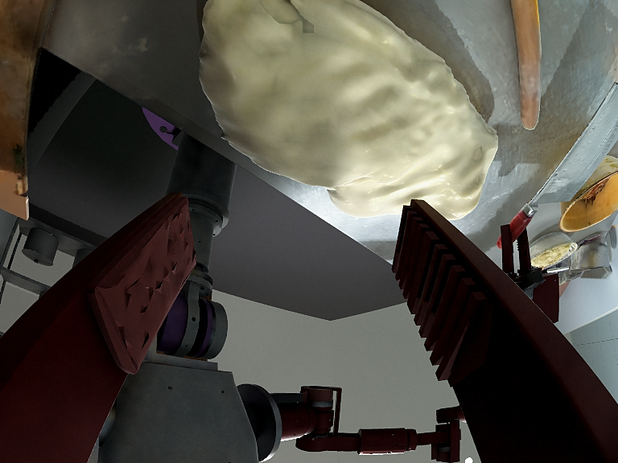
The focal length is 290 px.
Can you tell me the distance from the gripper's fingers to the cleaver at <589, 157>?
Approx. 16.2 in
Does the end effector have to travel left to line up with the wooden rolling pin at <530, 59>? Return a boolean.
False
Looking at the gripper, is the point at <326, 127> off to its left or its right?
Right
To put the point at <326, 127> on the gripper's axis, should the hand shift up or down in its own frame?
Up
